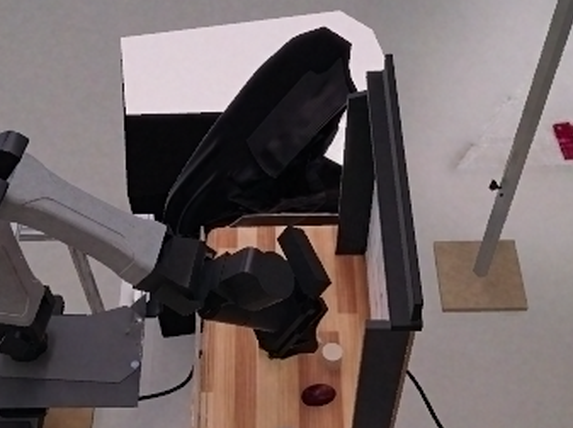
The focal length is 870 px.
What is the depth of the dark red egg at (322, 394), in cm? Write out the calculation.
Actual size ≈ 4.9 cm
Edge pixels: (300, 394), (336, 394)
Size in pixels = 336 - 300 = 36 px
Distance = focal length × actual size / size in pixels = 870 × 4.9 / 36 = 118.4 cm
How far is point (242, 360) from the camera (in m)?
1.246
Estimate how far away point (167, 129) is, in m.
1.588
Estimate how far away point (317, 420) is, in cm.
118.5
